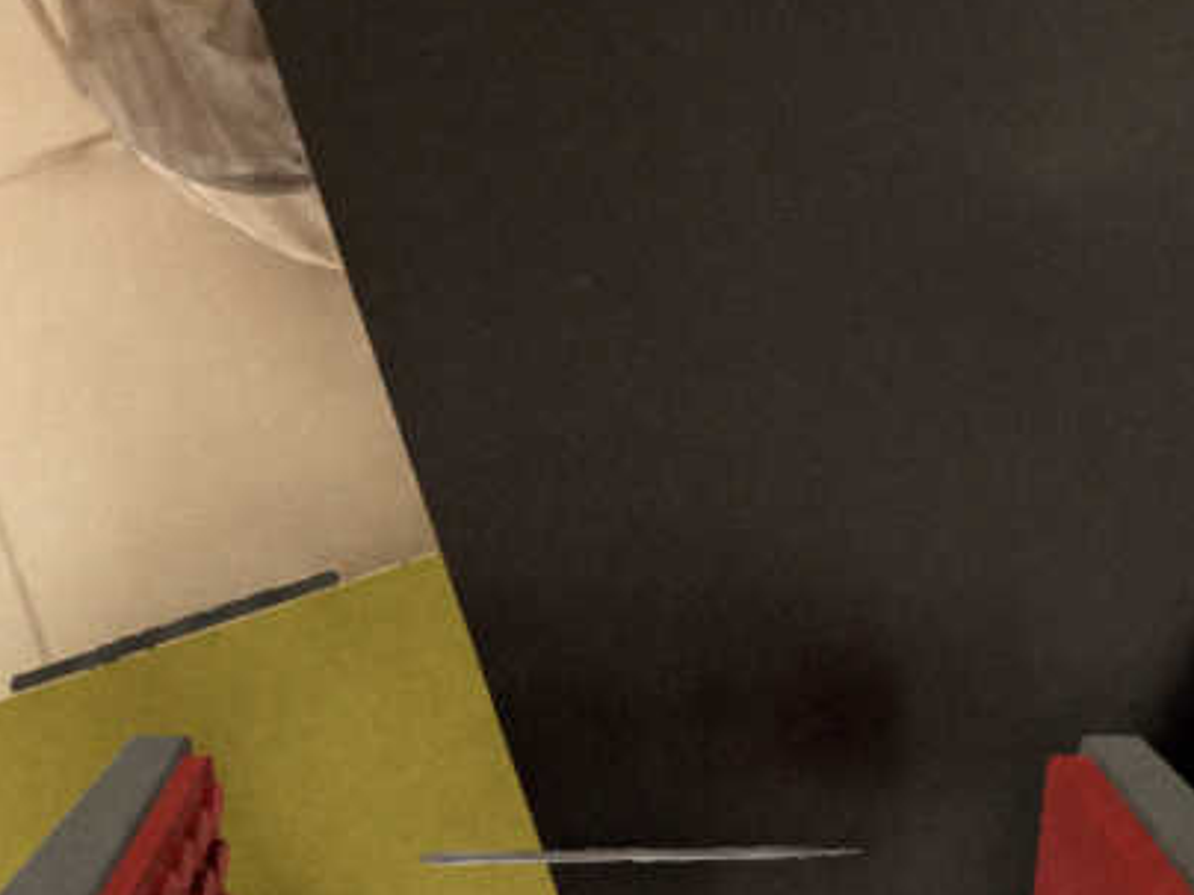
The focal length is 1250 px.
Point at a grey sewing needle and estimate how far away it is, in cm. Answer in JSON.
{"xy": [601, 855], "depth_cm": 12.6}
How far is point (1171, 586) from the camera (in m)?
0.13
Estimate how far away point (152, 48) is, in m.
0.58
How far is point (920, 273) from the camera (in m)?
0.13
